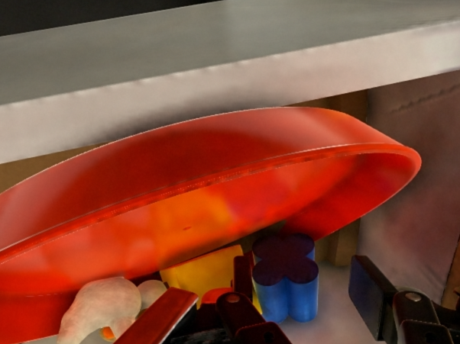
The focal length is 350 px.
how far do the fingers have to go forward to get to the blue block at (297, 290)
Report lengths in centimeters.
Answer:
1.5 cm
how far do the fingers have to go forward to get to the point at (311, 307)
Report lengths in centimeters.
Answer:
2.3 cm
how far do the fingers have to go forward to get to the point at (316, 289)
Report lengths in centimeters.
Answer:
2.0 cm
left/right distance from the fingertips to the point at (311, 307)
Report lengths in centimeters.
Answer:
right: 1.2 cm
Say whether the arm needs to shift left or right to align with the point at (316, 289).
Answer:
right
